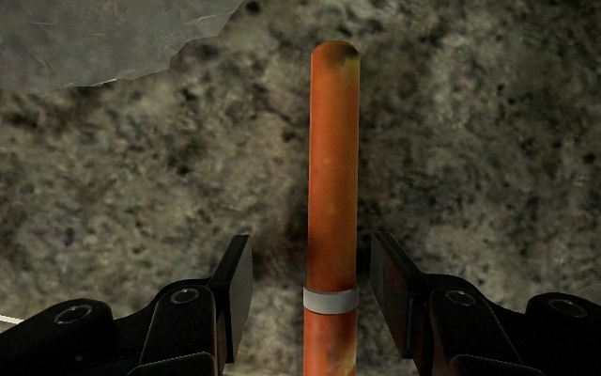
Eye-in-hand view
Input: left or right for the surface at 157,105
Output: Left.
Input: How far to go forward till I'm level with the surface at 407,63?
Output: 1.9 cm.
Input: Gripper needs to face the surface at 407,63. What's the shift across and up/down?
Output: 3.7 cm to the right; 7.3 cm up.
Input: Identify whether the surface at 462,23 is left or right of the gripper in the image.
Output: Right.
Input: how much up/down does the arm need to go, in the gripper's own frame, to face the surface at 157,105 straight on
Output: 5.7 cm up.
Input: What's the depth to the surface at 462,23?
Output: 11.4 cm.
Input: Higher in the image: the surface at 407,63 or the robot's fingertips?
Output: The surface at 407,63.
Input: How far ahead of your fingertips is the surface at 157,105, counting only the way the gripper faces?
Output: 0.9 cm.
